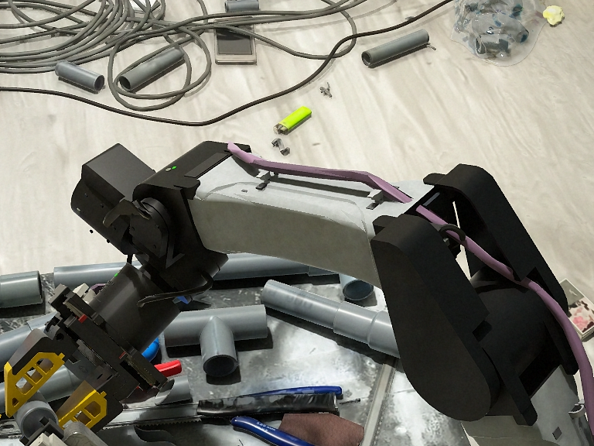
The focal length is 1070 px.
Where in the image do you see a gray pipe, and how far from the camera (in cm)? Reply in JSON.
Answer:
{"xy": [286, 301], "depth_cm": 108.1}

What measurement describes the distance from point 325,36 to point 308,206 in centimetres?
135.0

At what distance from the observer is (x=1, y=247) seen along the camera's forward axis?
5.063 ft

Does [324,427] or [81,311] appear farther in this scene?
[324,427]

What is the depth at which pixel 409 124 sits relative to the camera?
1.79 meters

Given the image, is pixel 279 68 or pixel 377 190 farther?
pixel 279 68

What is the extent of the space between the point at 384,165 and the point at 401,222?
1.11m

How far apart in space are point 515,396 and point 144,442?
1.436ft

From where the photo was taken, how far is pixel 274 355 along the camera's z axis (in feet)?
3.48

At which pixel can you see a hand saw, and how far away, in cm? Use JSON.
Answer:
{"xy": [298, 403], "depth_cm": 100.3}

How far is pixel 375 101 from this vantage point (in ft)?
6.03

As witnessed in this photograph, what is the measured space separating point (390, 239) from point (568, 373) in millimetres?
149

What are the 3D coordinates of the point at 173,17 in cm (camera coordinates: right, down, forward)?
(-23.1, -38.5, 200.3)

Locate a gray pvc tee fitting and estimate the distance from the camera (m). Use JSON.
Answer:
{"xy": [217, 354], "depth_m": 1.016}

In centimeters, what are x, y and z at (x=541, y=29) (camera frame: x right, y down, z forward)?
(46.5, -36.8, 202.6)

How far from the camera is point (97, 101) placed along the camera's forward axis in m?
1.80

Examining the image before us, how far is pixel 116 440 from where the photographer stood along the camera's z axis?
0.95 meters

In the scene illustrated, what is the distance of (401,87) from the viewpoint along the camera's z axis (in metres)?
1.87

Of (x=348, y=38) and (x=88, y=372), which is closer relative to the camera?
(x=88, y=372)

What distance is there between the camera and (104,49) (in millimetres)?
1899

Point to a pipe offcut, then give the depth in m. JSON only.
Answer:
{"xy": [376, 54], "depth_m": 1.900}
